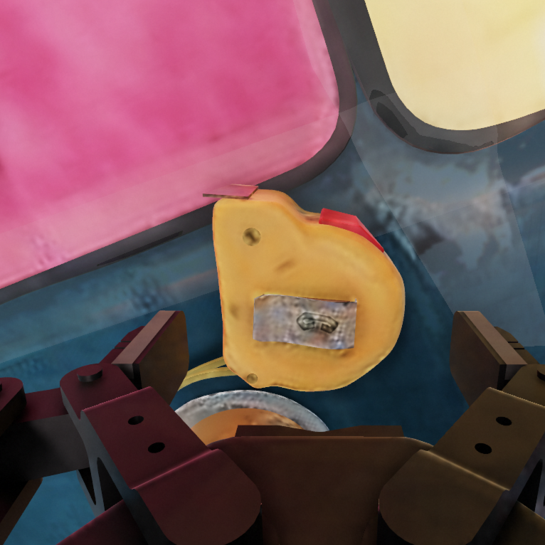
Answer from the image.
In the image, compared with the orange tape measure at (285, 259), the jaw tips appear lower.
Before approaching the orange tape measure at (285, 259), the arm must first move 0.4 inches to the left and 0.9 inches up.
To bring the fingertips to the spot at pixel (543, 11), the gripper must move 3.1 inches to the right, 4.1 inches up and 1.5 inches forward.
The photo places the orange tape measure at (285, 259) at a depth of 5.8 inches.
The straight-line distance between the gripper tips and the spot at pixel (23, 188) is 4.9 inches.
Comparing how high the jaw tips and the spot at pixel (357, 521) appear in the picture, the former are higher.
